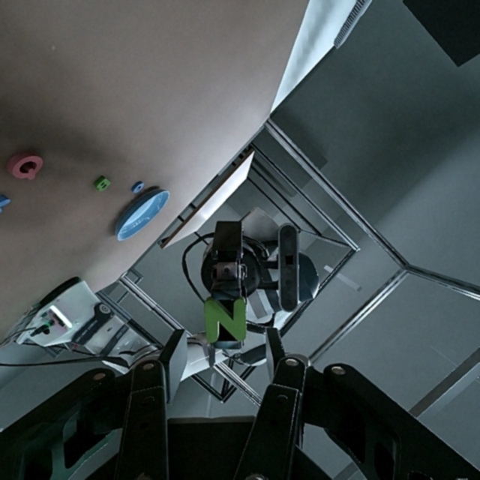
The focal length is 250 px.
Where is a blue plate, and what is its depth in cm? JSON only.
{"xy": [141, 218], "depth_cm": 80.6}
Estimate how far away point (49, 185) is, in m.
0.345
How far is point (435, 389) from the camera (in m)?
0.858
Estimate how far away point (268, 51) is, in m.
0.610
